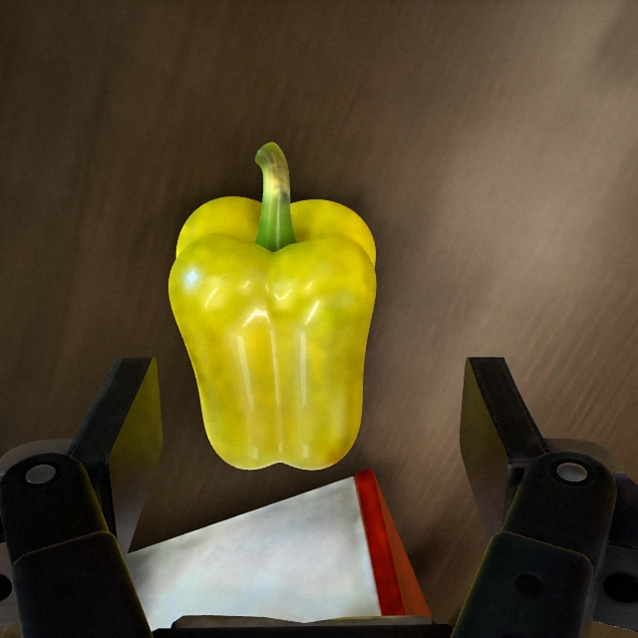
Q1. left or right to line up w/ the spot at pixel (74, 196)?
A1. Left.

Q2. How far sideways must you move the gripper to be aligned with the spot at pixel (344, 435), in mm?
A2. Right by 8 millimetres.

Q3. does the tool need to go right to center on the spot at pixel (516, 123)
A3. Yep.

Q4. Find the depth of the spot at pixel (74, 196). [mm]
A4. ~185 millimetres.

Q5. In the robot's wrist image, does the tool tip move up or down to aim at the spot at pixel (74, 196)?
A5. Up.

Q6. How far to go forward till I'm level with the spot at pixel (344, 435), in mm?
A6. ~7 millimetres.

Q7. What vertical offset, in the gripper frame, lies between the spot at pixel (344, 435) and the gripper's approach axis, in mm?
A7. Down by 16 millimetres.

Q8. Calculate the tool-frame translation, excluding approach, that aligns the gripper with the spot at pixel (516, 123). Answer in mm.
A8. Right by 48 millimetres, up by 47 millimetres.

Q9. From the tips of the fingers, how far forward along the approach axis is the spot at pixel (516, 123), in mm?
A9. ~41 millimetres.

